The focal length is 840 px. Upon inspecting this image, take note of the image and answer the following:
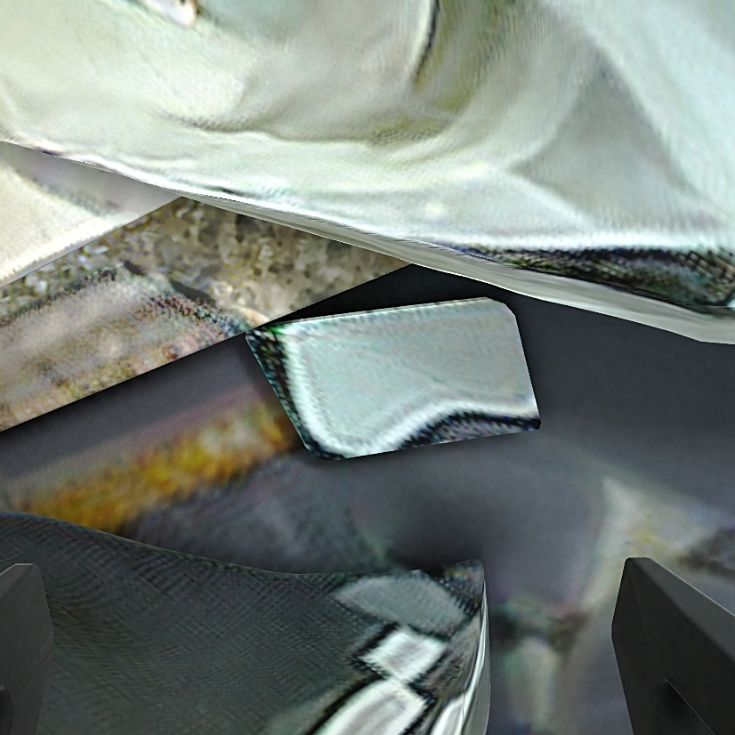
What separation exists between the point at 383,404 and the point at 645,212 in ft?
0.276

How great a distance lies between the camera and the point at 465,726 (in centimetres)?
21.0

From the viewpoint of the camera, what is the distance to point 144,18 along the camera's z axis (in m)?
0.177

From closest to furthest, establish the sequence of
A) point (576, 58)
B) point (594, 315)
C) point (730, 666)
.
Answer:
point (730, 666) < point (576, 58) < point (594, 315)

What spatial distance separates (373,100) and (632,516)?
0.130 m

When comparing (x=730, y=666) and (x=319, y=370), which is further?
(x=319, y=370)

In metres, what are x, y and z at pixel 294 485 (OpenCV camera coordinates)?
(-0.019, 0.031, 0.222)

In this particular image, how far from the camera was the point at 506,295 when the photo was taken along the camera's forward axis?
0.215 metres

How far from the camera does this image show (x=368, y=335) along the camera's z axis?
0.675ft

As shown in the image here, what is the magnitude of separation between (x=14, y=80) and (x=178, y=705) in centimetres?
13.8

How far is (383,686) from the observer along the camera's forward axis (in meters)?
0.193

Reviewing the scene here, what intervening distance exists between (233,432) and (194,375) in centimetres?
1.8

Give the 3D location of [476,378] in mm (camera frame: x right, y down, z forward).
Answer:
(27, 3, 209)

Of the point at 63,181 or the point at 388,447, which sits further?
the point at 388,447

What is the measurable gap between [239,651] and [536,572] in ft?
0.274

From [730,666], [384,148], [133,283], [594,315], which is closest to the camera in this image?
[730,666]

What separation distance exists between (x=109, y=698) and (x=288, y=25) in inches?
5.75

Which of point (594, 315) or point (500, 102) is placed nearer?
point (500, 102)

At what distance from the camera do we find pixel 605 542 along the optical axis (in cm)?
23.0

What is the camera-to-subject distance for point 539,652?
236 mm

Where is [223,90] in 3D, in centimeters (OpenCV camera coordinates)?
(-3.2, -6.1, 18.2)

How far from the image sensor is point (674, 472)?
0.227 meters

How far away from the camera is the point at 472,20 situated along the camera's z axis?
16.5 centimetres
